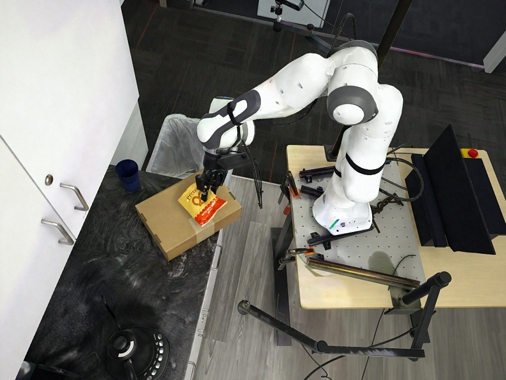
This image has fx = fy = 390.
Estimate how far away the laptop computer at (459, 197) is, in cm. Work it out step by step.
Real span: about 43.1 cm
Endpoints: (442, 132), (474, 252)
Apparent span = sqrt((474 - 442)^2 + (252 - 132)^2) = 124 px
Depth = focal length * real span / apparent span = 390 * 43.1 / 124 = 135.6 cm
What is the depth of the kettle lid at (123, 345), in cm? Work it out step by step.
Real span: about 7.6 cm
Endpoints: (107, 345), (136, 345)
Apparent span = 136 - 107 = 29 px
Depth = focal length * real span / apparent span = 390 * 7.6 / 29 = 102.2 cm
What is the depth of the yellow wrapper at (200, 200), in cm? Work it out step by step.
Real span: about 13.1 cm
Endpoints: (187, 188), (214, 214)
Apparent span = sqrt((214 - 187)^2 + (214 - 188)^2) = 37 px
Depth = focal length * real span / apparent span = 390 * 13.1 / 37 = 138.1 cm
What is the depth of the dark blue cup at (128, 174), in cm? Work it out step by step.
Real span: about 7.8 cm
Endpoints: (120, 180), (138, 169)
Apparent span = sqrt((138 - 120)^2 + (180 - 169)^2) = 21 px
Depth = focal length * real span / apparent span = 390 * 7.8 / 21 = 144.9 cm
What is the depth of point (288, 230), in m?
1.879
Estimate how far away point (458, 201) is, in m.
1.286
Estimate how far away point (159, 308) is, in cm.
131.2
